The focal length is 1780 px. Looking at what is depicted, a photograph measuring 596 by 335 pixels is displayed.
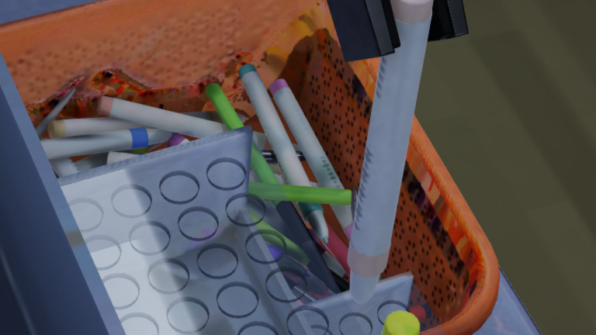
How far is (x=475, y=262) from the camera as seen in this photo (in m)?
0.86

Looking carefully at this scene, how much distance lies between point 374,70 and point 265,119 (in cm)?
7.8

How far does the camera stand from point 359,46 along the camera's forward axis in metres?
0.43

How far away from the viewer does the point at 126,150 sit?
98.1 centimetres

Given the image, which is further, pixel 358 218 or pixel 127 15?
pixel 127 15

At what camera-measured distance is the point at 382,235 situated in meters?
0.48

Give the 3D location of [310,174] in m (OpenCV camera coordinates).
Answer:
(0.007, 0.004, 1.002)

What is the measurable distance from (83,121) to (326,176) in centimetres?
13.5

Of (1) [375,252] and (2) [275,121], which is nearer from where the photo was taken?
(1) [375,252]

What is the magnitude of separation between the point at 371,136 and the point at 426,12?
4.6 centimetres

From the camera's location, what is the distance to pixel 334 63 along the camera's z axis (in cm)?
96.2

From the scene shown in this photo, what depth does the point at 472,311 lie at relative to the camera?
0.83 meters

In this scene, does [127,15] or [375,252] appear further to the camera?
[127,15]

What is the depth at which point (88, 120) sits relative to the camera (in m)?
0.96

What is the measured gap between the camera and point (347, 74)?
0.95 m

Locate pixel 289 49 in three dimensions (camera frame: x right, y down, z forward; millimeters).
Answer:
(-5, -66, 992)

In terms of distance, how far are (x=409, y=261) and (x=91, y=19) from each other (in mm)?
210
